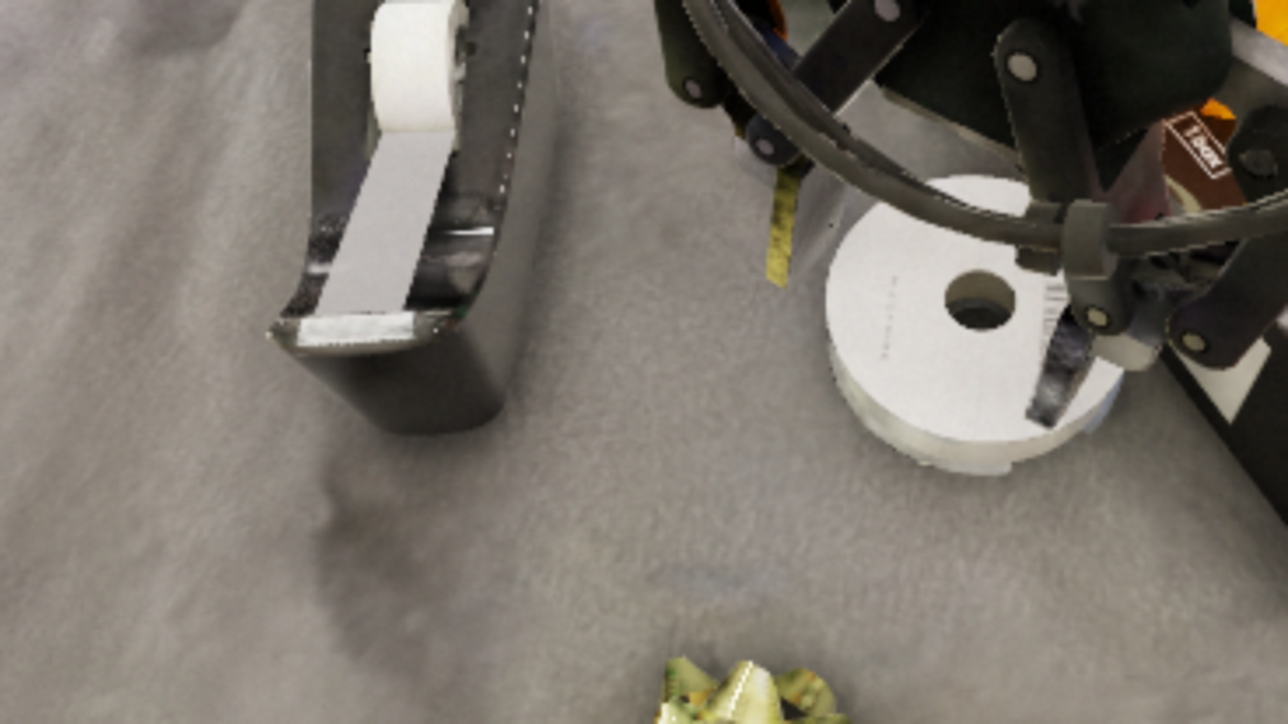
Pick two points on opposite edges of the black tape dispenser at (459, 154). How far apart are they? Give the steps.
Real size ~ 6.7 cm
Edges: (311, 138), (549, 165)
Size in the image = sqrt((549 - 311)**2 + (165 - 138)**2) = 240 px
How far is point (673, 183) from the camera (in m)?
0.398
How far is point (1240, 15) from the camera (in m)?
0.213
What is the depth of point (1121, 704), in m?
0.308
